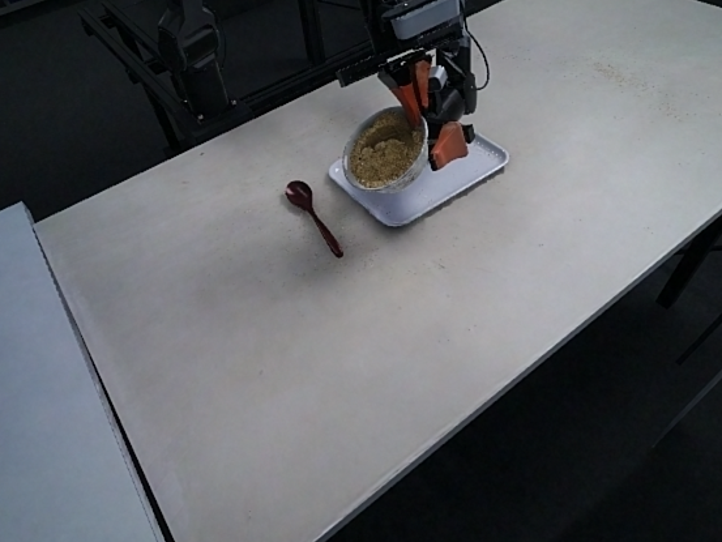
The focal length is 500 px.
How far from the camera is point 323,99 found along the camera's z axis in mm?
1009

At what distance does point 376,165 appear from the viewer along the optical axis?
68.2 cm

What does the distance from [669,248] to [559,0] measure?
2.551ft

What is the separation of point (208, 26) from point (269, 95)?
8.86 inches

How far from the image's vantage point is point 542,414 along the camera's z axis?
133.2 centimetres

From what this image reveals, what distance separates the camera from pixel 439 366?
2.009 ft

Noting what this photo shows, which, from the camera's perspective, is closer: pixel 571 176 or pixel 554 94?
pixel 571 176

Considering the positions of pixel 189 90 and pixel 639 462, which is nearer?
pixel 189 90

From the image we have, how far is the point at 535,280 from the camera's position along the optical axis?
683 mm

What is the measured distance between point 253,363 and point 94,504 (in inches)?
8.82

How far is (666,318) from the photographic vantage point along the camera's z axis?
4.881 ft

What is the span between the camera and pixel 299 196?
825mm

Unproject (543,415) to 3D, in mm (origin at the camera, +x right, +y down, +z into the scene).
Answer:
(479, 380, 1330)

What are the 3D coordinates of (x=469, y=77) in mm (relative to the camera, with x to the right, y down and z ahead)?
(174, -311, 818)

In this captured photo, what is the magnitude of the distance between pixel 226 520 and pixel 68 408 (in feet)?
0.830

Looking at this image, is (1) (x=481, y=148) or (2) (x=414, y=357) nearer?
(2) (x=414, y=357)

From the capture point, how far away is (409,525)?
46.72 inches
